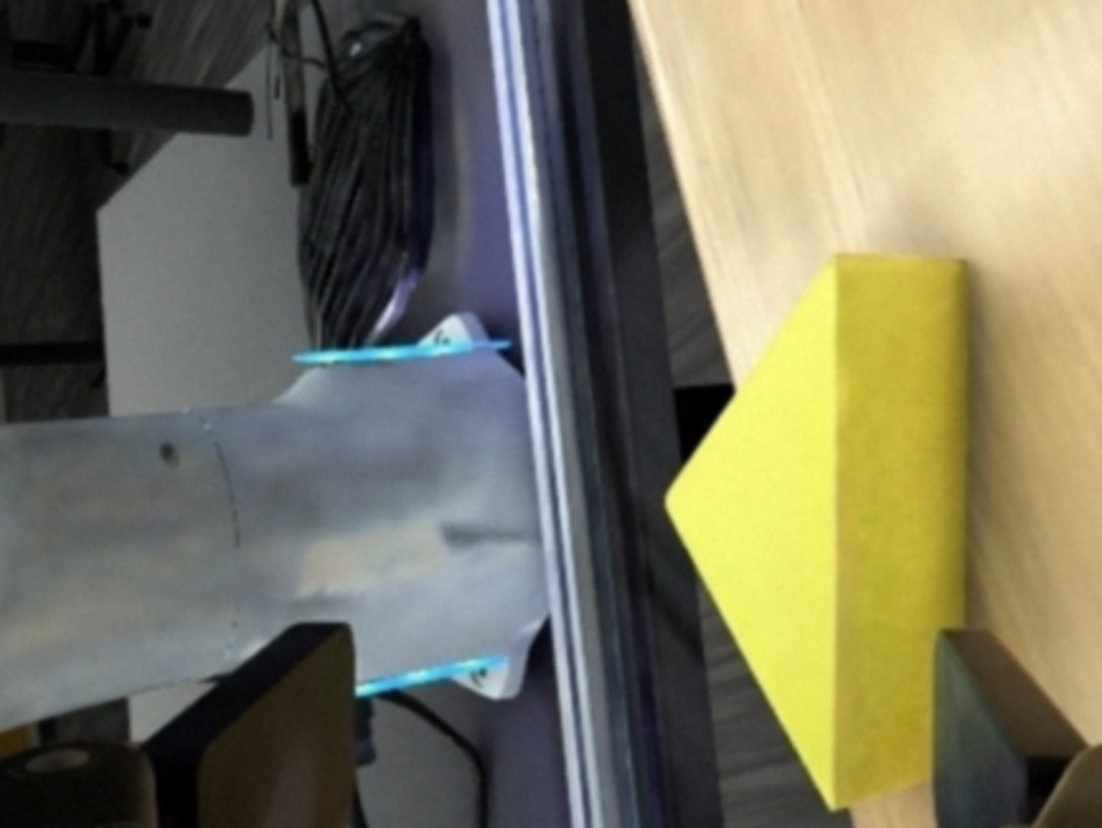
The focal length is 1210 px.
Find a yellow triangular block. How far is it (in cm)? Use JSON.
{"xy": [821, 585], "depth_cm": 22.5}
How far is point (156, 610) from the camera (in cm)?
44.5
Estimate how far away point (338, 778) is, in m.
0.124
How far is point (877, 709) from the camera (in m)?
0.230
